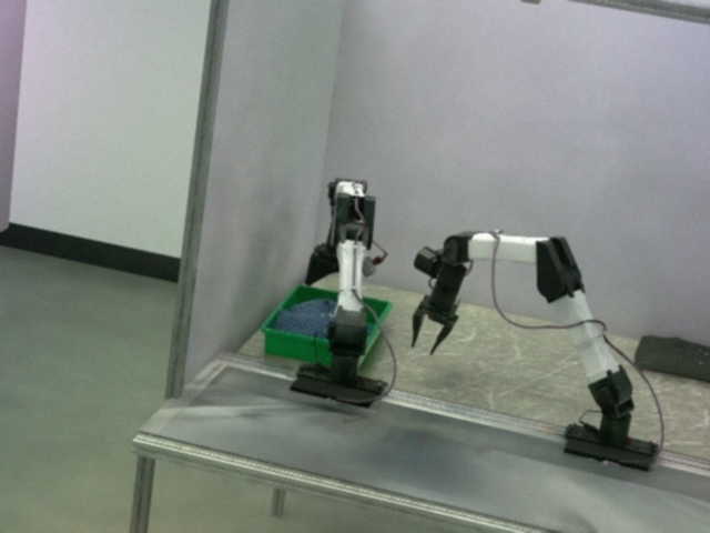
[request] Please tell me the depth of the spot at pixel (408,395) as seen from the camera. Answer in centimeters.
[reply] 387 cm.
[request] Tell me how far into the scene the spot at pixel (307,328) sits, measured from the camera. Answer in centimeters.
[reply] 401 cm.
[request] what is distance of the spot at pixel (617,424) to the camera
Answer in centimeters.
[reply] 369 cm.
